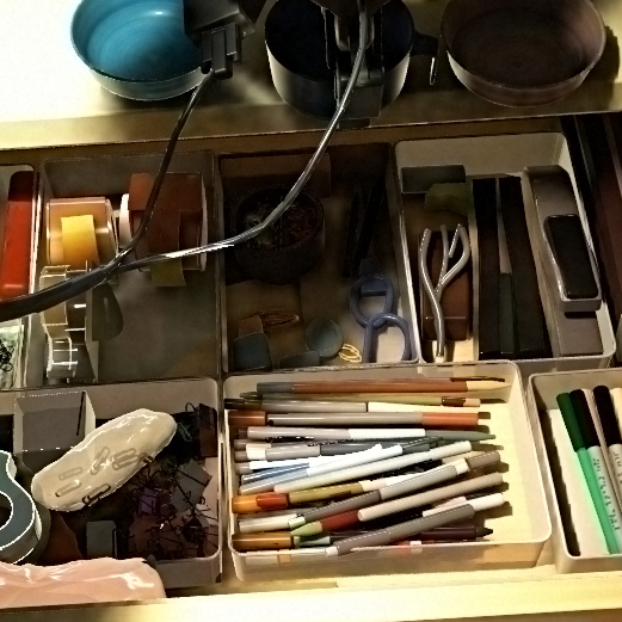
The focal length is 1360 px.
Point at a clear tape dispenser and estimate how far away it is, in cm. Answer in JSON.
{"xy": [86, 320], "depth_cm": 104.7}
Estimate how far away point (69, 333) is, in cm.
108.8
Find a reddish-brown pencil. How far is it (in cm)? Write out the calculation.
Position in the image: (253, 395)
Opposite edges: (240, 396), (479, 402)
Apparent span = sqrt((479 - 240)^2 + (402 - 396)^2) = 239 px
Actual span: about 18.2 cm
Depth = focal length * actual span / apparent span = 1360 * 18.2 / 239 = 103.6 cm
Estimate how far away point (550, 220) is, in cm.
109.1
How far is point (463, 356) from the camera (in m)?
1.095
